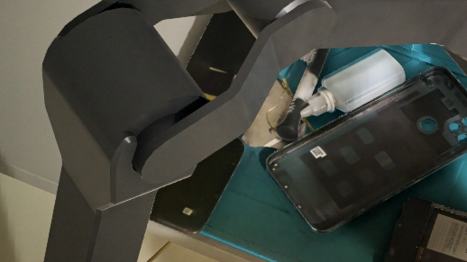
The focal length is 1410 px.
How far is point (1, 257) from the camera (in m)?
1.688
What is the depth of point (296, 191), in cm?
105.2
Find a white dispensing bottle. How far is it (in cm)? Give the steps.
Location: (352, 87)
Edges: (333, 96), (397, 61)
Size in pixels = sqrt((397 - 333)^2 + (96 - 61)^2) = 73 px
True size ≈ 6.0 cm
Distance = focal length * true size / size in pixels = 1410 * 6.0 / 73 = 115.9 cm
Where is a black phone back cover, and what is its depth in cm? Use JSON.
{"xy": [353, 149], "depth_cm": 107.5}
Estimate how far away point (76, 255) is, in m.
0.731
